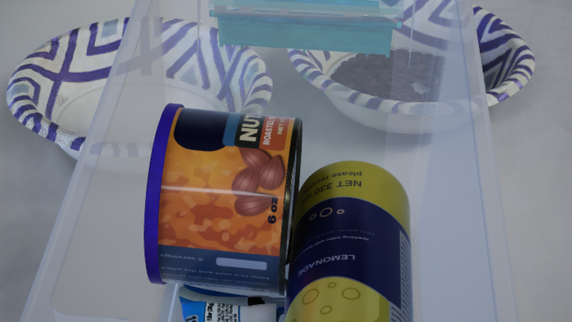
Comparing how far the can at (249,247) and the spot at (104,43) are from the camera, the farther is the spot at (104,43).
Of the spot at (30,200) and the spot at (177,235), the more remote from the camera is the spot at (30,200).
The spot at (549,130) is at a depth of 69.8 cm.
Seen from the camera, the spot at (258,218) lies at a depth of 51.0 cm.
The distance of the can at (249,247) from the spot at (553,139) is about 25.4 cm.
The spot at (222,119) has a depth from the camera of 53.3 cm.
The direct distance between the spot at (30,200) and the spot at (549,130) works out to 30.8 cm.
